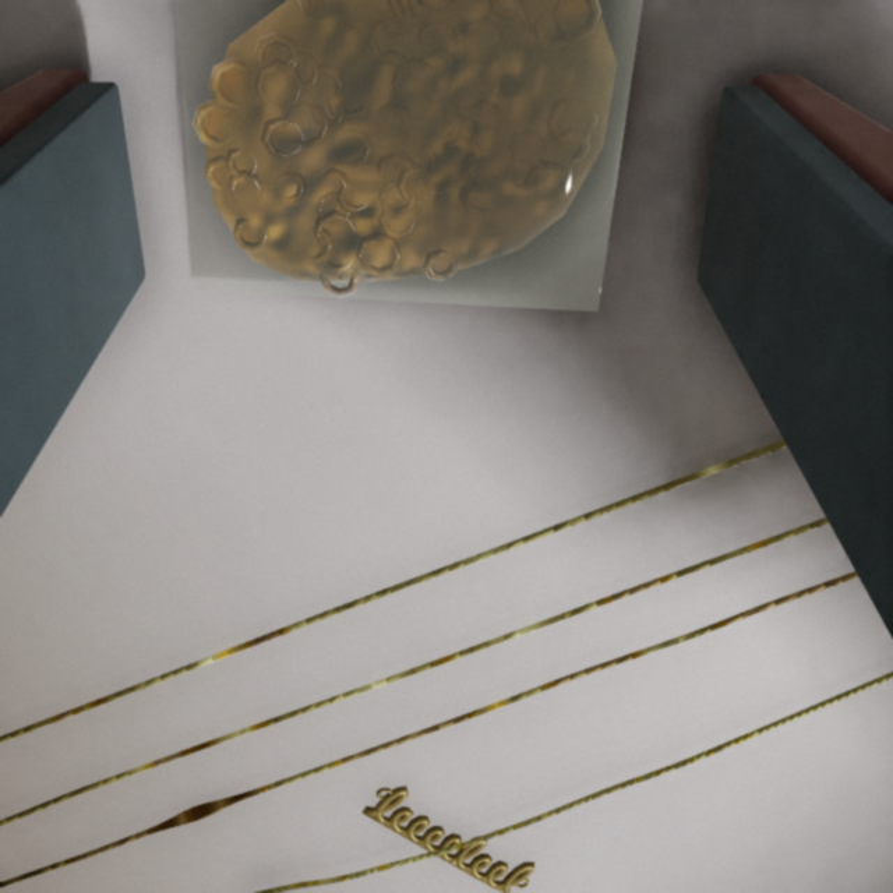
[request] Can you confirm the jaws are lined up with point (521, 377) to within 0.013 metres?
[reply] no
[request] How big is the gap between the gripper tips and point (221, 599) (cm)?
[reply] 6.5 centimetres
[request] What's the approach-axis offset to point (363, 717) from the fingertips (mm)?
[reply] 5 millimetres
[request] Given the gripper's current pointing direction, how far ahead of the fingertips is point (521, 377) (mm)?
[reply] 5 millimetres
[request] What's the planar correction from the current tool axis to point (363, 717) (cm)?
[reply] left by 0.9 centimetres and down by 8.0 centimetres
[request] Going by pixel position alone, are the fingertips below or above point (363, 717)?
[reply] above
